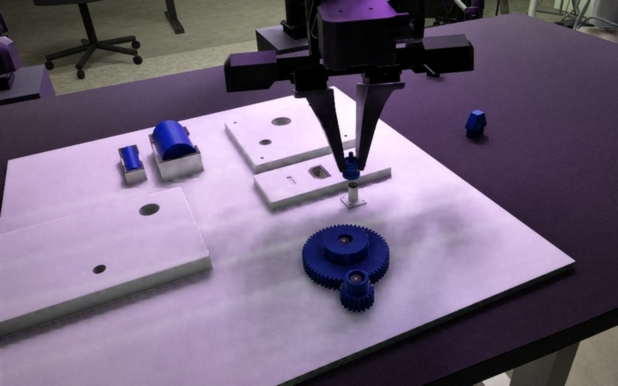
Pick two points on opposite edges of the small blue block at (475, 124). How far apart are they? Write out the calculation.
Physical size ≈ 2.9 cm
Opposite edges: (470, 138), (481, 111)
Apparent size = √((481 − 470)² + (138 − 111)²) = 29 px
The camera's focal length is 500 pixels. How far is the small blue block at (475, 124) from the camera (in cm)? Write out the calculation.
Distance from the camera = focal length × physical size / apparent size = 500 × 2.9 / 29 = 50.0 cm
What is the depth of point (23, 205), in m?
0.457
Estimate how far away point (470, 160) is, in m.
0.486
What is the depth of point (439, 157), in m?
0.494
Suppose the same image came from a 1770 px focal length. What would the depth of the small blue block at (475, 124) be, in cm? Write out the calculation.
Distance from the camera = focal length × physical size / apparent size = 1770 × 2.9 / 29 = 177.0 cm
